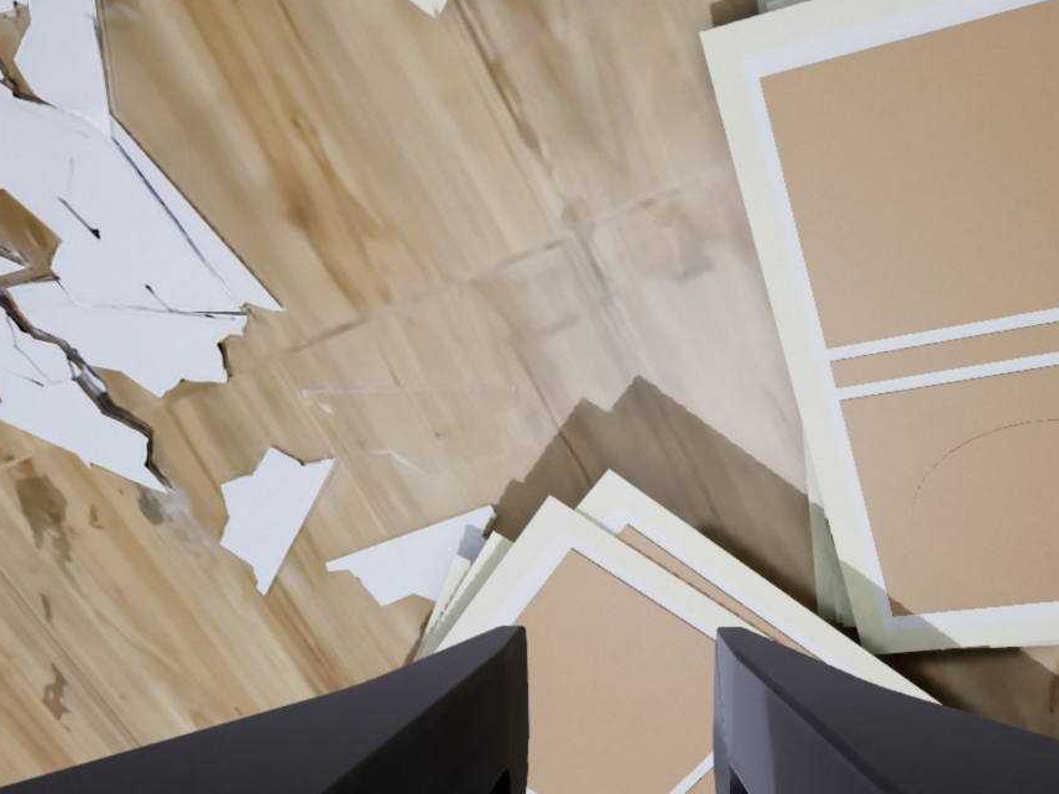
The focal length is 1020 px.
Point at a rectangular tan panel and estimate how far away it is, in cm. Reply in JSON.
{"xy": [1055, 510], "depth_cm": 38.1}
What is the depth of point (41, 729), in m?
0.599
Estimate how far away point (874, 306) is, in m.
0.364
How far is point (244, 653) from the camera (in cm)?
53.4
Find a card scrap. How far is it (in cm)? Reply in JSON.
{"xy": [161, 335], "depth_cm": 45.3}
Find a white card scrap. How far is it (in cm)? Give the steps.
Location: (281, 487)
Endpoints: (220, 485), (300, 526)
Size in the image = sqrt((300 - 220)**2 + (526 - 485)**2) = 90 px
Physical size ~ 4.3 cm
Distance from the camera = focal length * physical size / size in the image = 1020 * 4.3 / 90 = 48.7 cm
